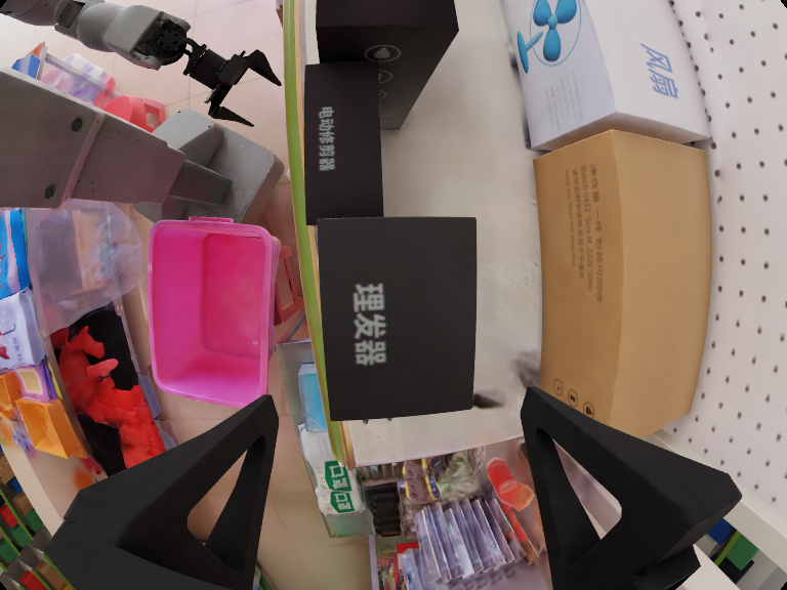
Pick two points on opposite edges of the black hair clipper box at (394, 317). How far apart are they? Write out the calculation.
True span ≈ 6.1 cm
Edge pixels: (321, 320), (476, 314)
Span in pixels = √((476 - 321)² + (320 - 314)²) = 155 px
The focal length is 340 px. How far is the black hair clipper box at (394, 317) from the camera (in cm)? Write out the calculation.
Distance from the camera = focal length × true span / span in pixels = 340 × 6.1 / 155 = 13.4 cm
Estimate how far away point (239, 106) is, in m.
1.39
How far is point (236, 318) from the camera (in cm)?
115.4
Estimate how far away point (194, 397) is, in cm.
87.1
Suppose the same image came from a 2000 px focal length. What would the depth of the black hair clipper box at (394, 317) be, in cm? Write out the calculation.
Distance from the camera = focal length × true span / span in pixels = 2000 × 6.1 / 155 = 78.7 cm
